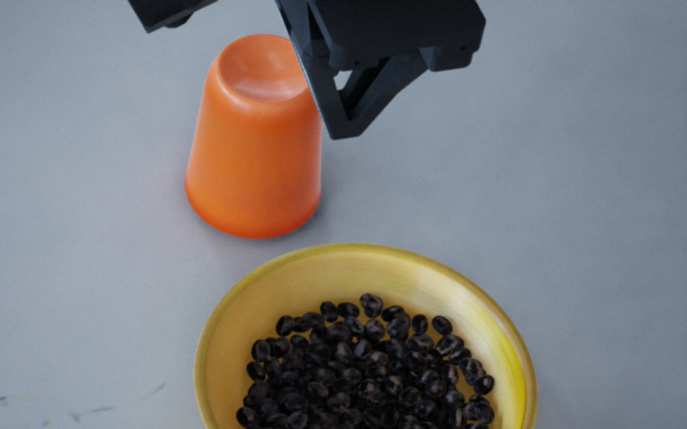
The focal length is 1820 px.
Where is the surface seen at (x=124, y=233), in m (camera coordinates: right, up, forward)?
(-0.108, -0.010, 0.902)

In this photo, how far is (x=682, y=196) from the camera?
961mm

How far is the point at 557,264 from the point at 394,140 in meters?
0.112

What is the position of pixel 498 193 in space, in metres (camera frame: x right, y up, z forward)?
(0.081, 0.011, 0.948)

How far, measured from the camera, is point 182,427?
83.3 centimetres

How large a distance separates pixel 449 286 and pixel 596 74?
0.725 ft

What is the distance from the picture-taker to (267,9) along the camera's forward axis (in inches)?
40.01

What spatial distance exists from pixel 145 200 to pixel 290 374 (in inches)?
5.71

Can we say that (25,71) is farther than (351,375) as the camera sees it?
Yes

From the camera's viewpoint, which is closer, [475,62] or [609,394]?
[609,394]

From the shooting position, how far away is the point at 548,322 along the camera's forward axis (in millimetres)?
897

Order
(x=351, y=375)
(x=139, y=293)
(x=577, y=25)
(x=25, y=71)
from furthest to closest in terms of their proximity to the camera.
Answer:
(x=577, y=25), (x=25, y=71), (x=139, y=293), (x=351, y=375)

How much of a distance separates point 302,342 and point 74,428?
0.364 feet

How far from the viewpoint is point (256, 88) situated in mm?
856

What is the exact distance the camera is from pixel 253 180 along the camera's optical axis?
2.884 feet

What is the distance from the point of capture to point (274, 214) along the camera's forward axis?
0.899 m

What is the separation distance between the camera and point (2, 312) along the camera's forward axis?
0.863 metres
